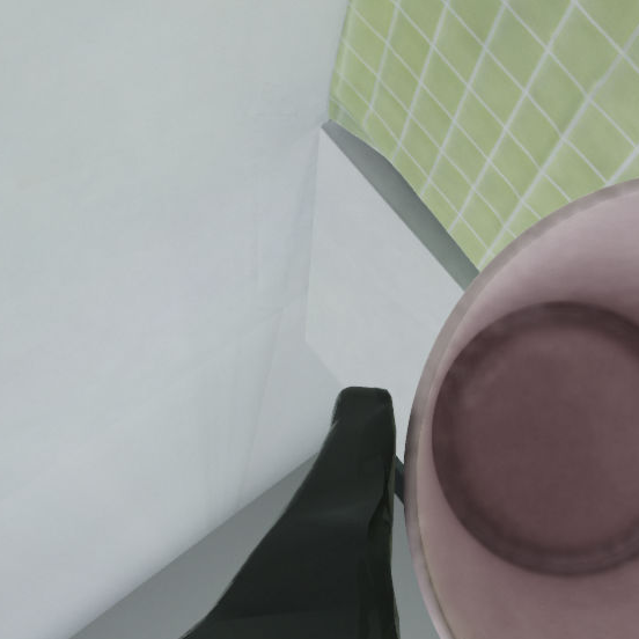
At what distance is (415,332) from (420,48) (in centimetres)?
41.8

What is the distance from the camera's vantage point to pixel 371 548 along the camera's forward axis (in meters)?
0.078

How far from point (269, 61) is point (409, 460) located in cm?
65.5

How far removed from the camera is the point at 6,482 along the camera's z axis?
131.4 cm

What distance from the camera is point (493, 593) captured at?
16.2 cm

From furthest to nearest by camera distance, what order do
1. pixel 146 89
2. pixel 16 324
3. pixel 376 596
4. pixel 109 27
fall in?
pixel 16 324, pixel 146 89, pixel 109 27, pixel 376 596

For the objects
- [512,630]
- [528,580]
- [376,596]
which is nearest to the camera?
[376,596]

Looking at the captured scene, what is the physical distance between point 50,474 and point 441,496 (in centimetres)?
133.8

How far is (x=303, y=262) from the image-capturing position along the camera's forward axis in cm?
133.7

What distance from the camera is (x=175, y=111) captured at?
702mm

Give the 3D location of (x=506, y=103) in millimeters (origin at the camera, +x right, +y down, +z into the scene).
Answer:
(124, -143, 621)

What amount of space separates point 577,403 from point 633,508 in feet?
0.077

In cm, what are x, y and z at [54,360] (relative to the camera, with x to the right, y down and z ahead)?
(-27.4, 4.2, 101.3)

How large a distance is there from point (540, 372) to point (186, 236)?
2.560 feet

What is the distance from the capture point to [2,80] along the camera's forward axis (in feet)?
1.765

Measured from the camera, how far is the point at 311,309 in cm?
133.4

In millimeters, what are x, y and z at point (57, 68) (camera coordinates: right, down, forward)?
(-154, -147, 561)

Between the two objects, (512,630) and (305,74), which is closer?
(512,630)

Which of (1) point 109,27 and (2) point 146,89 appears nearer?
(1) point 109,27

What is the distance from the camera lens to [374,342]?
117.6 cm

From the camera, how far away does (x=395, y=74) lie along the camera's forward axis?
727 mm

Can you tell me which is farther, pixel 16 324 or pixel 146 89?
pixel 16 324

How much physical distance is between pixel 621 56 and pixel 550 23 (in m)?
0.053
